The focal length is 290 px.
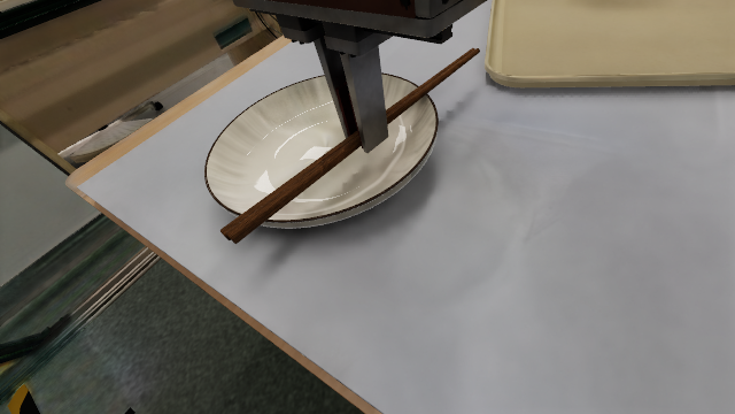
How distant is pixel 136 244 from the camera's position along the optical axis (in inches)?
44.32

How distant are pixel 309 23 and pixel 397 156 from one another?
0.353 feet

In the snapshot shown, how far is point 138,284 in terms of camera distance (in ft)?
3.266

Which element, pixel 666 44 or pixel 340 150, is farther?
pixel 666 44

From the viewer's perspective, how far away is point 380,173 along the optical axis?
0.222 meters

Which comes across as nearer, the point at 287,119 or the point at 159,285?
the point at 287,119

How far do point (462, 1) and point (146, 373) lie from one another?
1.066 metres

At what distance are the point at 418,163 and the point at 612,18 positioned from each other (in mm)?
323

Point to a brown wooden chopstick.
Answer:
[255,207]

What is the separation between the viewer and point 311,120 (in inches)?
11.33

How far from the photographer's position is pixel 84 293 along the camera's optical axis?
1.013 metres

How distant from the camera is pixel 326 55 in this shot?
16.9cm

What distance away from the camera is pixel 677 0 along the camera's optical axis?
1.049 feet

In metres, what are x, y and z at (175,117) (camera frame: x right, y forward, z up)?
(-0.271, 0.415, 0.125)

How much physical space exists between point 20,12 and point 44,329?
3.000ft

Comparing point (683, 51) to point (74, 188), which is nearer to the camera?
point (683, 51)

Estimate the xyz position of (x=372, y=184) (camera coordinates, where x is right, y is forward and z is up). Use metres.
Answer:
(0.004, 0.215, 0.016)

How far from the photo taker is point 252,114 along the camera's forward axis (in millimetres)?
276
